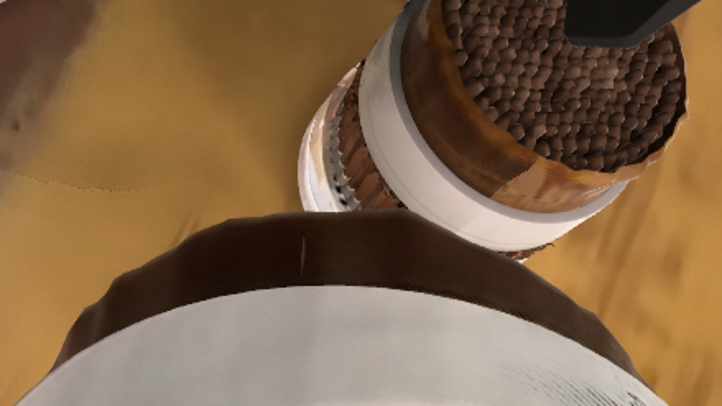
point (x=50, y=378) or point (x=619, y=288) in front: Point (x=50, y=378)
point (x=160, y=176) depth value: 36.1 cm
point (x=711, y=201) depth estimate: 44.4 cm
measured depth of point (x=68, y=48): 36.5 cm
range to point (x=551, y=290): 12.5 cm
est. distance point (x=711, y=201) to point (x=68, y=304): 25.1 cm
